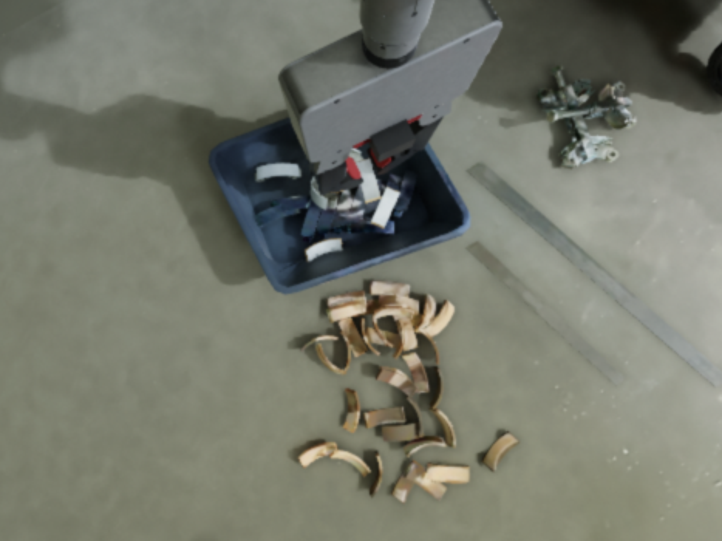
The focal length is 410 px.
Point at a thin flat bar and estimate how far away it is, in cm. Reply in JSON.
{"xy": [486, 257], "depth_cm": 67.0}
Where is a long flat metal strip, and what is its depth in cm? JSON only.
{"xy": [665, 333], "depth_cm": 63.8}
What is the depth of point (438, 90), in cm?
38.2
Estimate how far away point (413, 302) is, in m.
0.655
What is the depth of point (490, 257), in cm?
66.9
